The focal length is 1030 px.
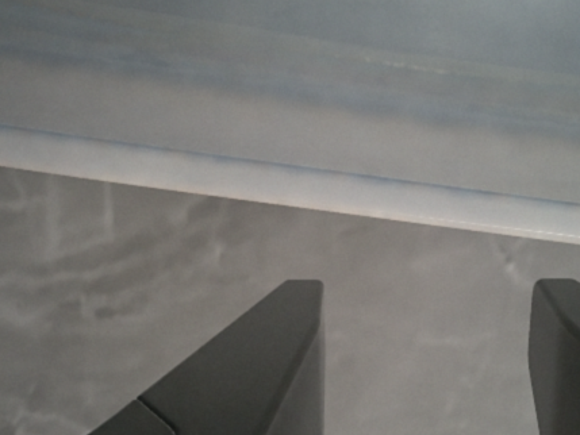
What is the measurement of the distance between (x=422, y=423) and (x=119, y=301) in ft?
0.23

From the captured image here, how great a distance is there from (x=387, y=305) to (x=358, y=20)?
6.0 cm

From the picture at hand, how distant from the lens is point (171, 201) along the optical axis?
21.7 cm

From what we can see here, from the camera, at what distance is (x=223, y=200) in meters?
0.22

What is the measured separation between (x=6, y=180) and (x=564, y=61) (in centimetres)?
11.7

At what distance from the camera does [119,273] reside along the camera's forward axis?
0.720 feet

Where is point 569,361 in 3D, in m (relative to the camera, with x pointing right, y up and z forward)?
(0.025, -0.013, 0.091)

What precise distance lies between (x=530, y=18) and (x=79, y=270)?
4.21 inches

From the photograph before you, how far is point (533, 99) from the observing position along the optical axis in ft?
0.68

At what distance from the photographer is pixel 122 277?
0.22 m

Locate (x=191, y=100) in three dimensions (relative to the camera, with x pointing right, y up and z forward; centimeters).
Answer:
(-1.8, 2.1, 19.1)

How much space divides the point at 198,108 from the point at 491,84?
0.202 feet

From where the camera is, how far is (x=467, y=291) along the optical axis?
216mm

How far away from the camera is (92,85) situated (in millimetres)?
192

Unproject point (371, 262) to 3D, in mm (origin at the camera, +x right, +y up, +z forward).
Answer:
(17, -10, 216)

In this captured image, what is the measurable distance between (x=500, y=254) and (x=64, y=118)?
9.7 centimetres

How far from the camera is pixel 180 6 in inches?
8.22

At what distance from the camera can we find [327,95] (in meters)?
0.20
